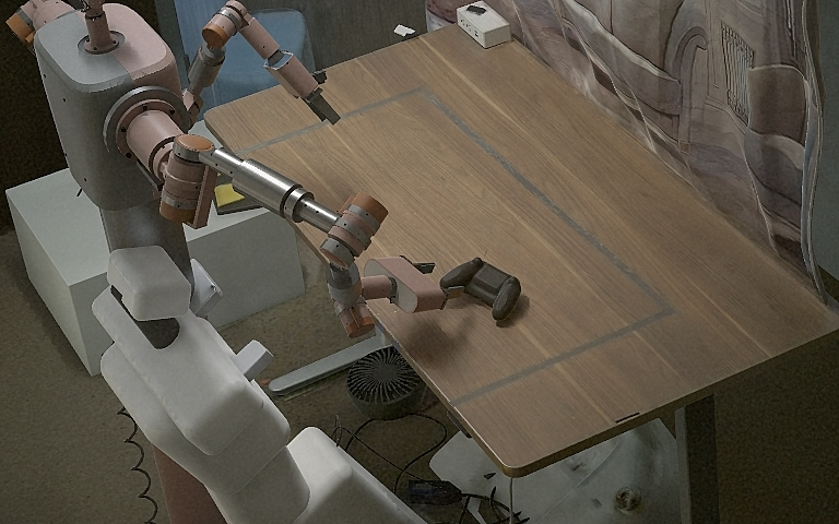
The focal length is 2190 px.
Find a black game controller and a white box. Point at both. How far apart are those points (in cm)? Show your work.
Black game controller: at (500, 287), depth ~ 428.2 cm
White box: at (474, 22), depth ~ 511.3 cm
Difference across the image ~ 61.2 cm
Depth difference = 511.3 - 428.2 = 83.1 cm
Straight-line distance = sqrt(difference across the image**2 + depth difference**2) = sqrt(61.2**2 + 83.1**2) = 103.2 cm
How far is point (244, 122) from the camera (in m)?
4.96
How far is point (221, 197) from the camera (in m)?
5.72
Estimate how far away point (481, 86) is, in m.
4.97
